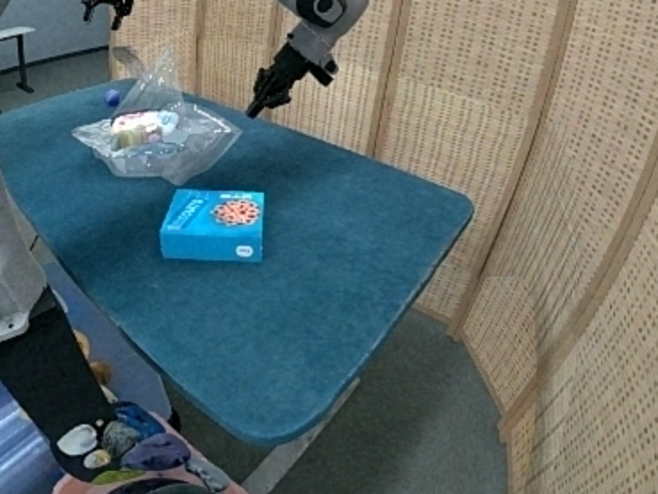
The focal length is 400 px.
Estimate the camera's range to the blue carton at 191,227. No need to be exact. 57 centimeters
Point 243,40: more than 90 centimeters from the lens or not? yes
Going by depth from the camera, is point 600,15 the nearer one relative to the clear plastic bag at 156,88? yes
